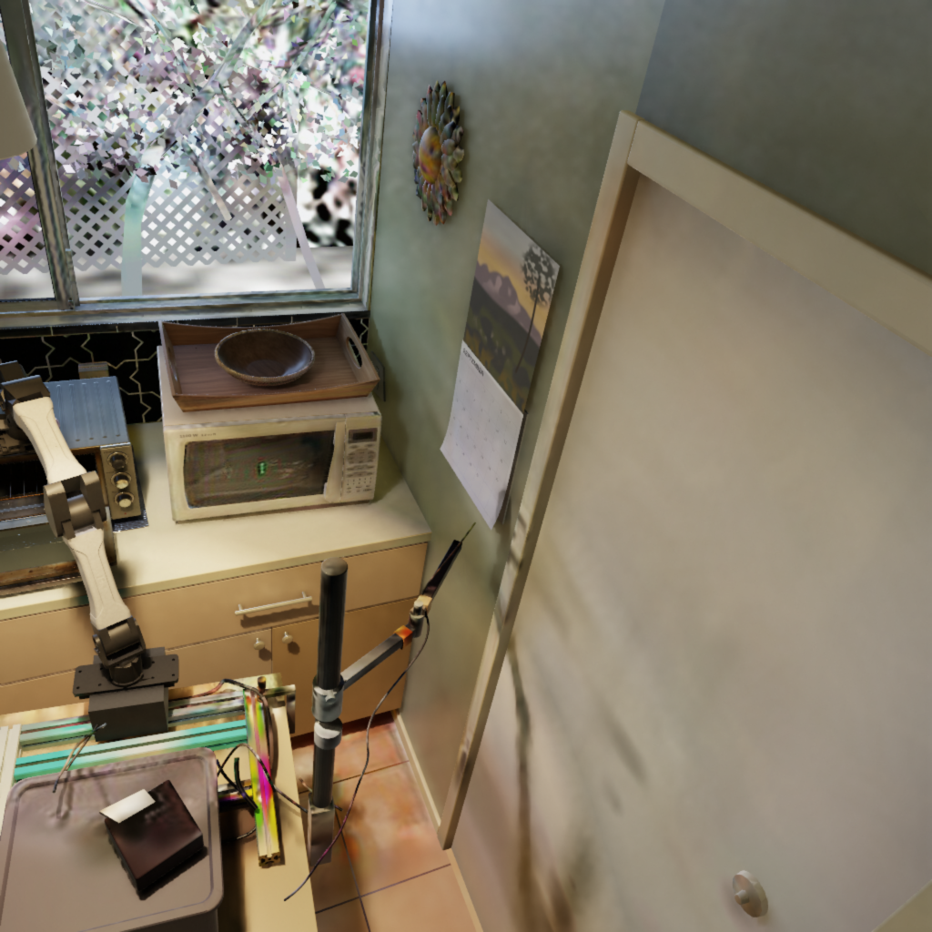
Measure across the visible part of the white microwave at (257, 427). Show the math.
True size: about 51.8 cm
Edges: (163, 435), (382, 417)
Size in pixels = sqrt((382 - 163)^2 + (435 - 417)^2) = 220 px
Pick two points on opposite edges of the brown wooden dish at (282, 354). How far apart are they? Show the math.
True size: about 24.8 cm
Edges: (214, 357), (314, 357)
Size in pixels = 314 - 214 = 100 px
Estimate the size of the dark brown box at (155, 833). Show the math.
True size: about 14.1 cm
Edges: (134, 793), (173, 868)
Size in pixels = sqrt((173 - 134)^2 + (868 - 793)^2) = 85 px
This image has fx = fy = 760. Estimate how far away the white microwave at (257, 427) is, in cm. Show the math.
Distance = focal length * true size / size in pixels = 760 * 51.8 / 220 = 178.9 cm
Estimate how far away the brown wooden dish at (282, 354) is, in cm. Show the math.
Distance = focal length * true size / size in pixels = 760 * 24.8 / 100 = 188.5 cm
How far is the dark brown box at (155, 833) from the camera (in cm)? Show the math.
Distance = focal length * true size / size in pixels = 760 * 14.1 / 85 = 126.1 cm
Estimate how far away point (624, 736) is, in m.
1.33
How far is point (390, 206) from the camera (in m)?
2.02
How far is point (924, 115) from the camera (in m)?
0.69
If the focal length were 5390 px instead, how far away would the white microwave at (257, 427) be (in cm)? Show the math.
Distance = focal length * true size / size in pixels = 5390 * 51.8 / 220 = 1269.1 cm
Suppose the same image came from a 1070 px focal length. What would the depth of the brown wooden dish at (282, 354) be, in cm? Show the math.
Distance = focal length * true size / size in pixels = 1070 * 24.8 / 100 = 265.4 cm
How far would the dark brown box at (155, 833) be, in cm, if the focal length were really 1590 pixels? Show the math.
Distance = focal length * true size / size in pixels = 1590 * 14.1 / 85 = 263.8 cm
